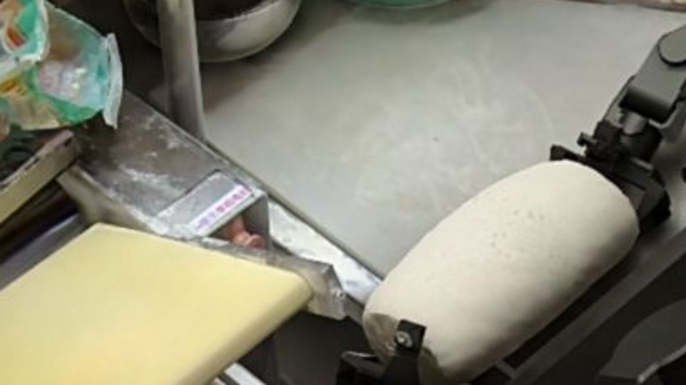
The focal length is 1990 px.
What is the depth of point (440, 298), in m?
2.126
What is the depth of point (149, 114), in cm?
239.6
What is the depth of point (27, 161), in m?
2.310
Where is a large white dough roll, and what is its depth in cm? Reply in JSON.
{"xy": [519, 287], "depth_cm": 214.5}
